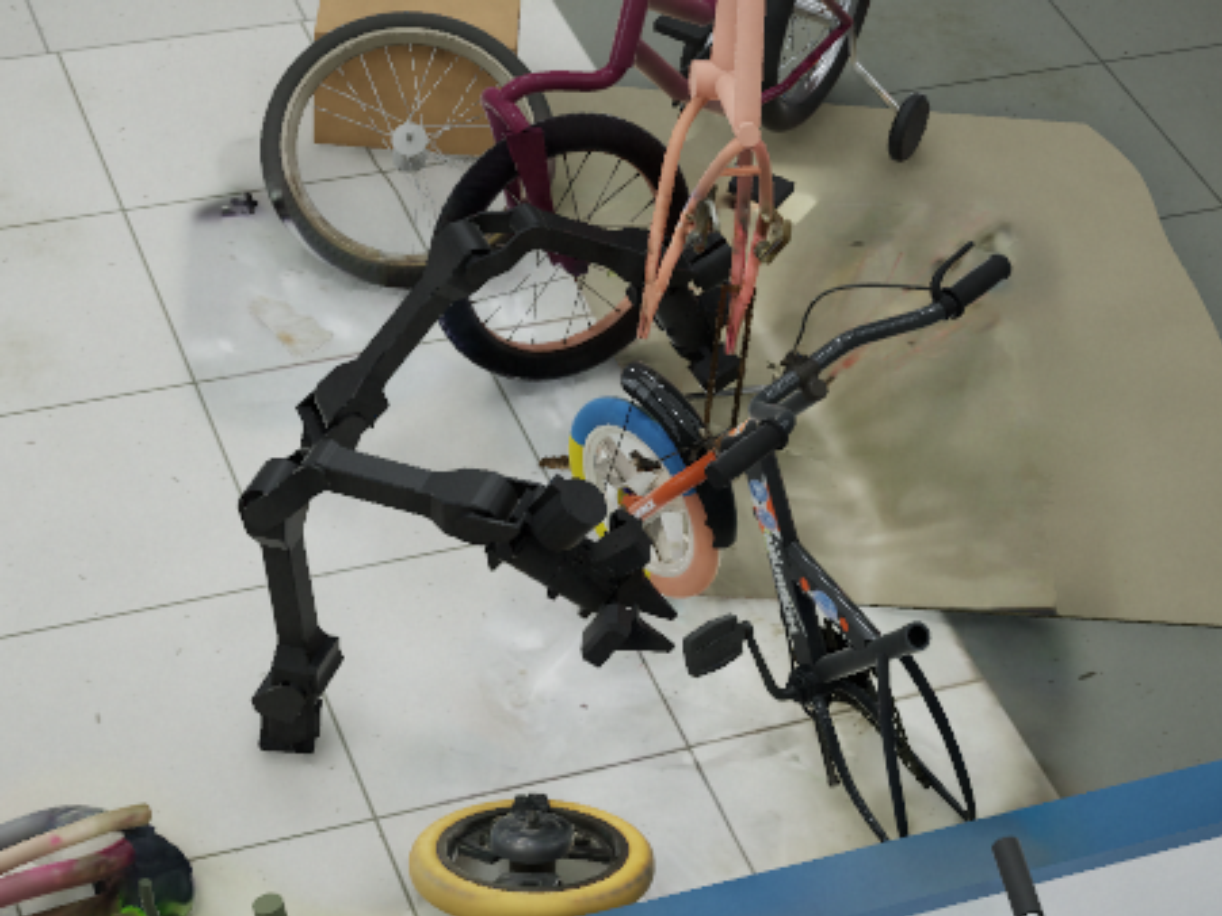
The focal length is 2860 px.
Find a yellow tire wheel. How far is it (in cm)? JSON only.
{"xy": [543, 822], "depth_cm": 315.5}
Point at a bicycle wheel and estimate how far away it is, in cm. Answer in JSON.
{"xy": [291, 201], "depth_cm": 398.6}
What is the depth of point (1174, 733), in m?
3.506
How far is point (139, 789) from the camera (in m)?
3.270
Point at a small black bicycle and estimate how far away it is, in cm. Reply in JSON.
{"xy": [713, 470], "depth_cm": 294.7}
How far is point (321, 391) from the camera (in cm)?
361.9
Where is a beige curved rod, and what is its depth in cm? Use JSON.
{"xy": [41, 849], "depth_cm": 306.0}
